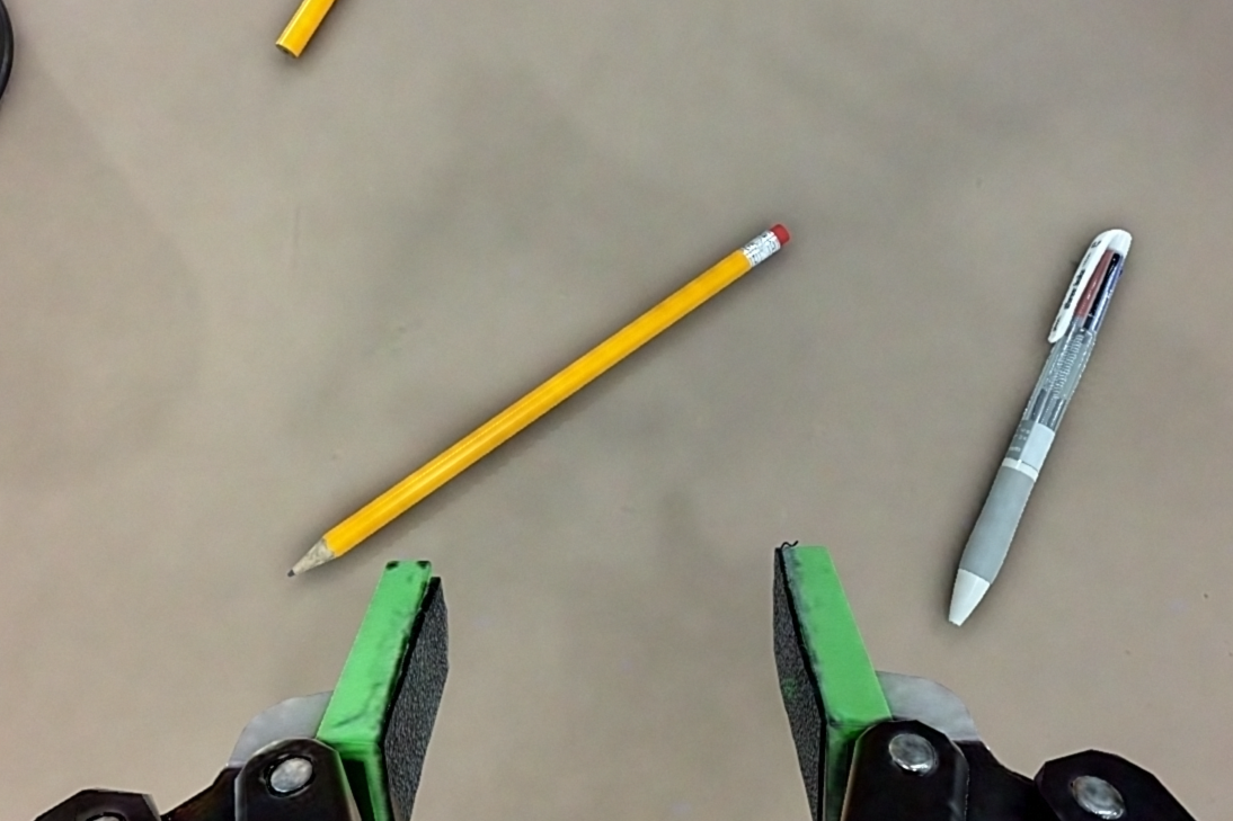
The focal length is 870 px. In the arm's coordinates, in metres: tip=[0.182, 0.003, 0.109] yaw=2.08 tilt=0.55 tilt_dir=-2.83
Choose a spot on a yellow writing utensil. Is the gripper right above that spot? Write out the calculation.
Yellow writing utensil: at (441, 469)
Going straight down, the gripper lands at: (570, 542)
Error right in the picture ≈ -0.038 m
Error up in the picture ≈ 0.022 m
Picture right, in the arm's axes = (cos(yaw), sin(yaw)) = (cos(2.08), sin(2.08)) = (-0.487, 0.873)
Picture up, in the arm's axes = (-sin(yaw), cos(yaw)) = (-0.873, -0.487)
Move = error right × picture right + error up × picture up = -0.038 × (-0.487, 0.873) + 0.022 × (-0.873, -0.487) = (-0.001, -0.044) m
Target = tip + move = (0.182, 0.003) + (-0.001, -0.044) = (0.181, -0.041) m
Distance to move = √((-0.001)² + (-0.044)²) = 0.044 m
Lined up (within 0.02 m)? 0.044 ≥ 0.02, so no
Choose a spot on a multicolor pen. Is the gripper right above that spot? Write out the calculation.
Multicolor pen: at (985, 538)
Going straight down, the gripper lands at: (570, 542)
Error right in the picture ≈ 0.126 m
Error up in the picture ≈ -0.003 m
Picture right, in the arm's axes = (cos(yaw), sin(yaw)) = (cos(2.08), sin(2.08)) = (-0.487, 0.873)
Picture up, in the arm's axes = (-sin(yaw), cos(yaw)) = (-0.873, -0.487)
Move = error right × picture right + error up × picture up = 0.126 × (-0.487, 0.873) + (-0.003) × (-0.873, -0.487) = (-0.059, 0.111) m
Target = tip + move = (0.182, 0.003) + (-0.059, 0.111) = (0.123, 0.114) m
Distance to move = √((-0.059)² + 0.111²) = 0.126 m
Lined up (within 0.02 m)? 0.126 ≥ 0.02, so no
